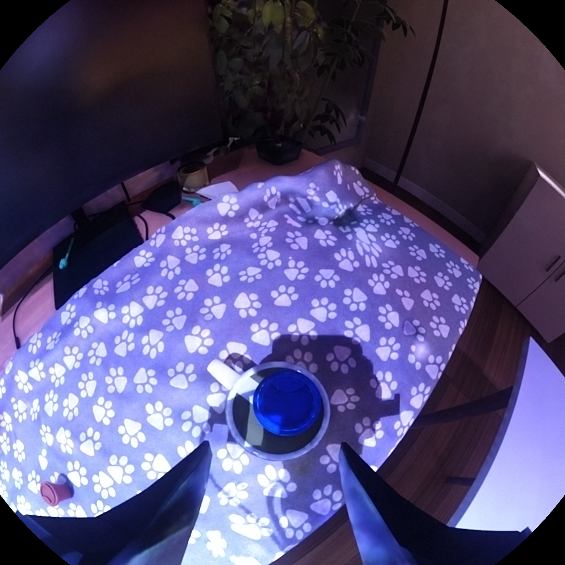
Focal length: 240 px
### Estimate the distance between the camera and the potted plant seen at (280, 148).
517 mm

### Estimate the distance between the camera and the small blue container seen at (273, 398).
122 mm

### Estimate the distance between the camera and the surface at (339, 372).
259 mm

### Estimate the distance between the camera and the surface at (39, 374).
209 mm

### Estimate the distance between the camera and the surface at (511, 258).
1045 mm

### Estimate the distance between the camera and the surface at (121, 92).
206 mm

